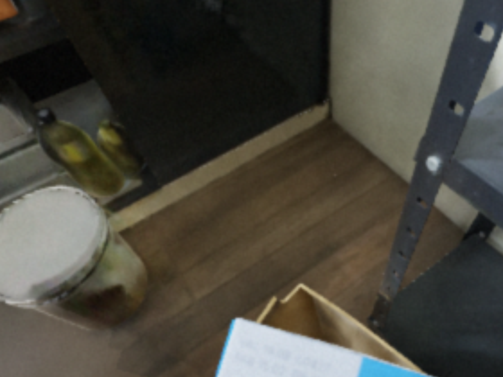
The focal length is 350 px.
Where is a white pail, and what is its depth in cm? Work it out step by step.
Position in the image: (74, 264)
Opposite edges: (47, 314), (86, 192)
Span in the image = √((86 − 47)² + (314 − 192)²) = 128 px
True span ≈ 20.2 cm
Depth = focal length × true span ÷ span in the image = 350 × 20.2 ÷ 128 = 55.2 cm
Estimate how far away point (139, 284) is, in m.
0.693
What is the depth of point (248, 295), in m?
0.710
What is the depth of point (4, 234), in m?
0.569
